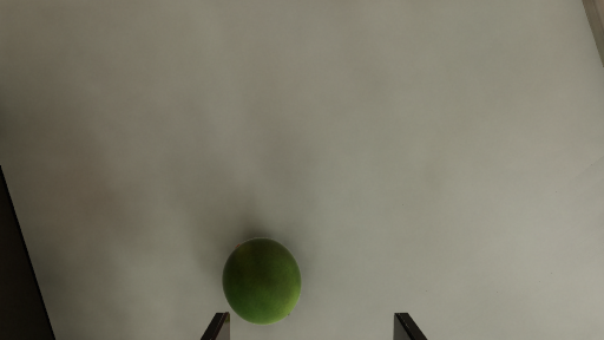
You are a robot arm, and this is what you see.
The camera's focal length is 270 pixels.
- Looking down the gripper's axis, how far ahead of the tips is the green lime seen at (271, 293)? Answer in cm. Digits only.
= 2.6
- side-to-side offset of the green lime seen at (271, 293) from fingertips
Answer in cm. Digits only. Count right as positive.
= -2.5
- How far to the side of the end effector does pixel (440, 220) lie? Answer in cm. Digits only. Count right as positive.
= +11.3
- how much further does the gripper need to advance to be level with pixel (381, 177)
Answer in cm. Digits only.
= 7.9
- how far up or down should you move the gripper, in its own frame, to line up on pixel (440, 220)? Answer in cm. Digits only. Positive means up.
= +3.9
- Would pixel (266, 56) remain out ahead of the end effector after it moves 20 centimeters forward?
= no
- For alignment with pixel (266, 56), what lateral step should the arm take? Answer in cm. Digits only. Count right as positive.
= -3.6
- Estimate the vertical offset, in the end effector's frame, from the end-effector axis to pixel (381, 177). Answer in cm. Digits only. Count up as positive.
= +7.5
